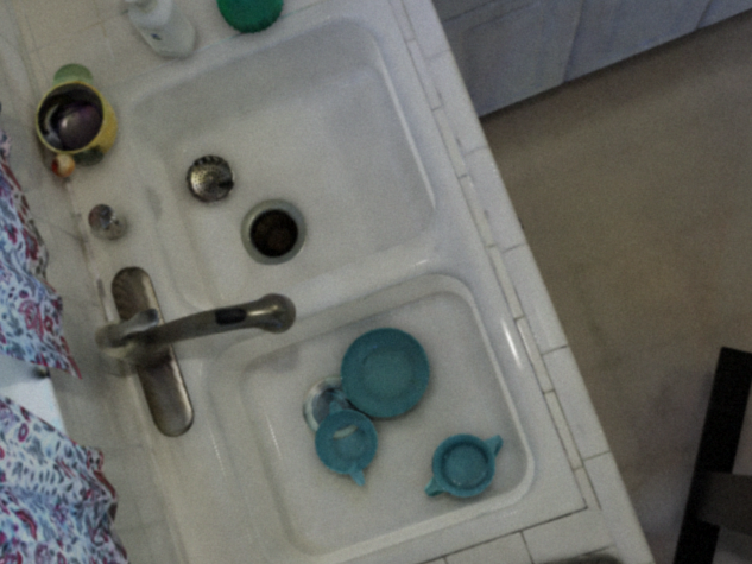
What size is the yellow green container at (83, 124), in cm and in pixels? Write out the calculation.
Physical span ≈ 15.0 cm
Opposite edges: (55, 72), (93, 166)
Span in pixels = √((93 − 55)² + (166 − 72)²) = 101 px
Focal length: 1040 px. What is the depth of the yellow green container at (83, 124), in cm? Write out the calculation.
Depth = focal length × physical span / span in pixels = 1040 × 15.0 / 101 = 154.5 cm
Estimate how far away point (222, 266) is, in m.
1.767
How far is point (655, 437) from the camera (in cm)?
229.6
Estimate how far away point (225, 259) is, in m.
1.769
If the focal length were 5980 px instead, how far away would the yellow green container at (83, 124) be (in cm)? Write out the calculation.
Depth = focal length × physical span / span in pixels = 5980 × 15.0 / 101 = 888.1 cm
